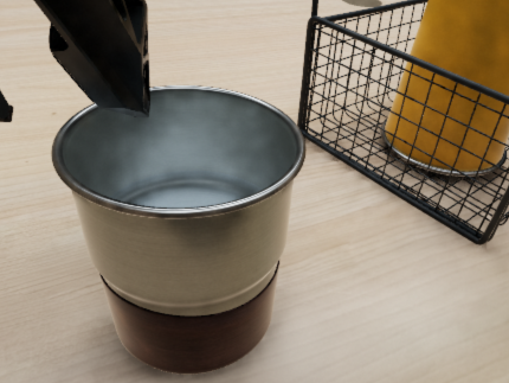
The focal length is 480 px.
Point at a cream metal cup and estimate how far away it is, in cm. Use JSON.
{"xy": [188, 238], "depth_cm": 13.4}
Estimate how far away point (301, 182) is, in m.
0.288
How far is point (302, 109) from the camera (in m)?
0.316
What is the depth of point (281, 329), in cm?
20.3
